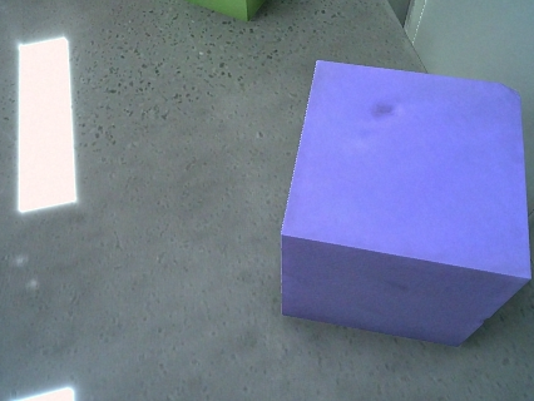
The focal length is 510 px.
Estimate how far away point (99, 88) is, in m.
0.234
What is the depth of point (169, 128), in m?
0.221
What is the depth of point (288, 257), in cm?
13.6
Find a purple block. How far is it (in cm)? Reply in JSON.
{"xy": [385, 221], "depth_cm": 12.7}
